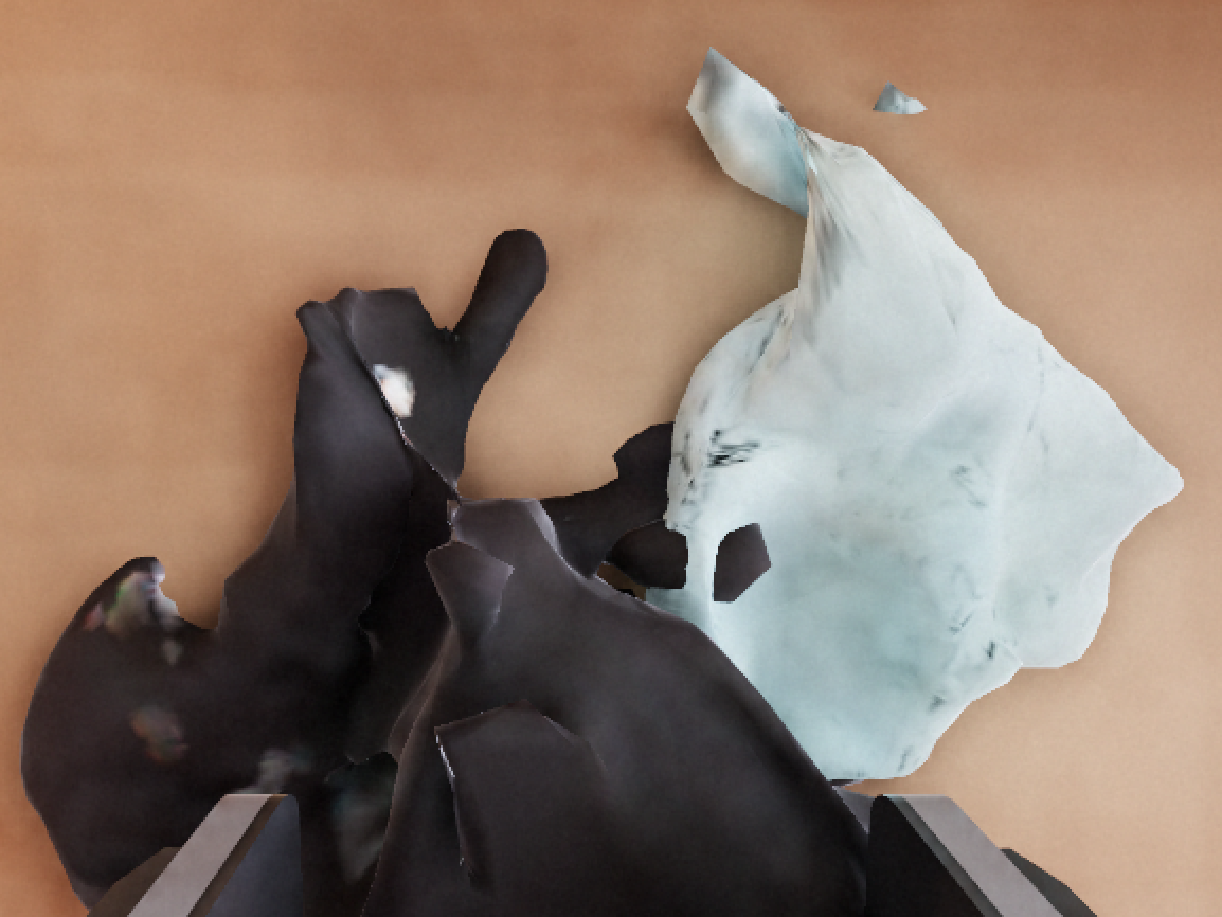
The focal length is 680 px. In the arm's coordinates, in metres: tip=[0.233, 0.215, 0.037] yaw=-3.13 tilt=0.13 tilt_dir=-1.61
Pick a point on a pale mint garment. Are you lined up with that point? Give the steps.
Pale mint garment: pixel (987, 471)
Spot straight below the gripper: (573, 747)
Error right in the picture: about 0.063 m
Error up in the picture: about 0.045 m
Picture right, in the arm's axes = (cos(yaw), sin(yaw)) = (cos(-3.13), sin(-3.13)) = (-1.000, -0.012)
Picture up, in the arm's axes = (-sin(yaw), cos(yaw)) = (0.012, -1.000)
Move = error right * picture right + error up * picture up = 0.063 * (-1.000, -0.012) + 0.045 * (0.012, -1.000) = (-0.062, -0.046) m
Goal = tip + move = (0.233, 0.215) + (-0.062, -0.046) = (0.171, 0.169) m
Distance to move = sqrt((-0.062)^2 + (-0.046)^2) = 0.077 m
Lined up (within 0.02 m)? 0.077 >= 0.02, so no
